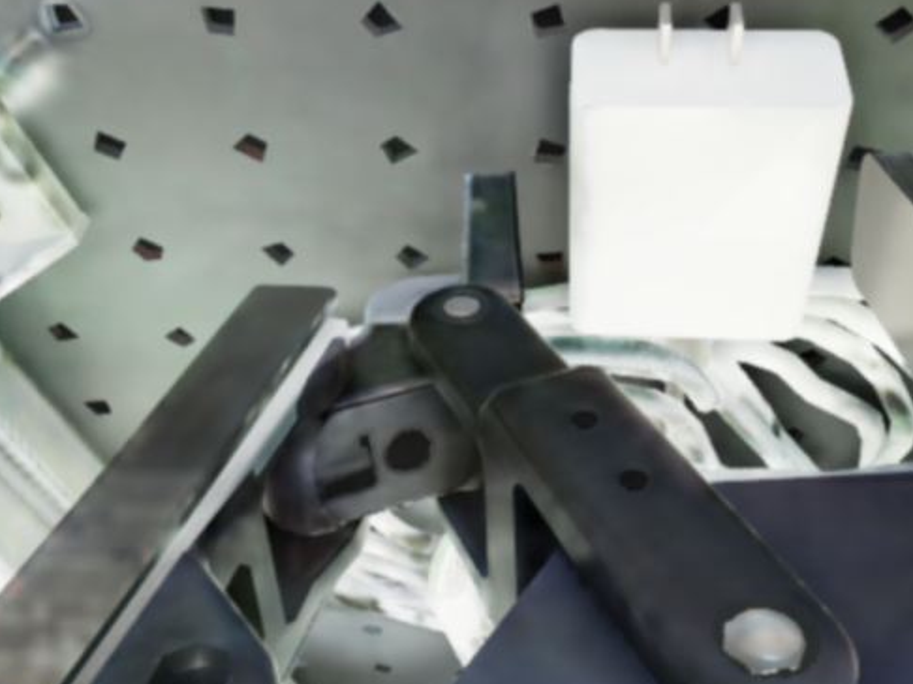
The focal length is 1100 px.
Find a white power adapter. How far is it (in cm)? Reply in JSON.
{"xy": [662, 256], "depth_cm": 17.0}
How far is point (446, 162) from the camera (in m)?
0.186
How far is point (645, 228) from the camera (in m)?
0.166
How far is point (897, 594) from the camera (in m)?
0.084
